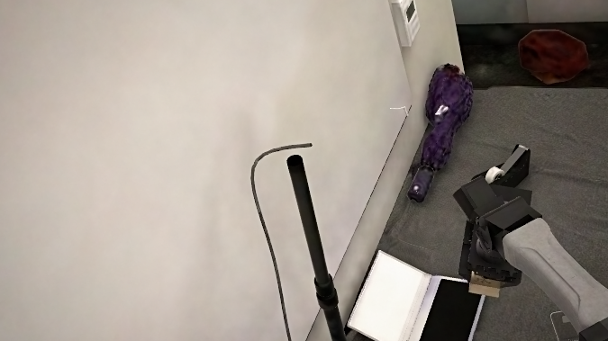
Seen from the camera, the purple umbrella near [453, 110] lies at a depth of 178.3 cm.
The camera is separated from pixel [465, 175] by 169.8 cm.
Checking pixel [242, 76] against pixel [123, 265], the farther from the camera turns out to be pixel [242, 76].
The estimated depth of pixel [507, 197] from the camera is 117.7 cm.
Seen from the camera, pixel [511, 258] lies at a depth of 100.4 cm.
Seen from the camera, pixel [499, 112] lies at a depth of 182.2 cm.
The purple umbrella near [453, 110] lies at a distance from pixel [499, 112] of about 13.1 cm.
The distance from pixel [507, 197] to pixel [499, 221] is 17.2 cm.
